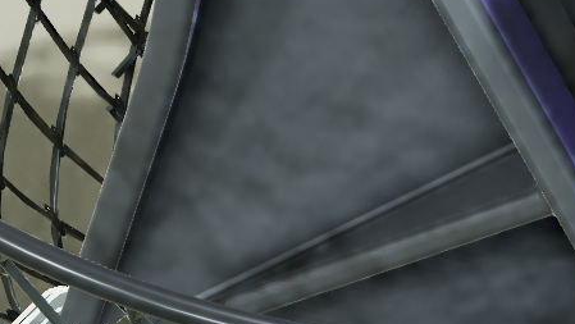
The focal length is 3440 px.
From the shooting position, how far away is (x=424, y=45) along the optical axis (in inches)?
13.34

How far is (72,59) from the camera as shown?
436 millimetres

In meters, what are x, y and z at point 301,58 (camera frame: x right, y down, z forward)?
(0.001, -0.010, 0.341)

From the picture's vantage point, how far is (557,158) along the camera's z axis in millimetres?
324

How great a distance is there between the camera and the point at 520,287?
34.7cm

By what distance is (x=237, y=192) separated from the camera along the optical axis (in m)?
0.35

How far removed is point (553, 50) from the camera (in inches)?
15.66

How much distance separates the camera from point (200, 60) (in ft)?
1.12

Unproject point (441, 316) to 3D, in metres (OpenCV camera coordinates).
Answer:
(0.016, 0.016, 0.349)

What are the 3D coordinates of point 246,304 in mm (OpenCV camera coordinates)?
(-4, 14, 347)

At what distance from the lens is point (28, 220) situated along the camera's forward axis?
45.5 cm

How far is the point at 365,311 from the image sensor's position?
350mm
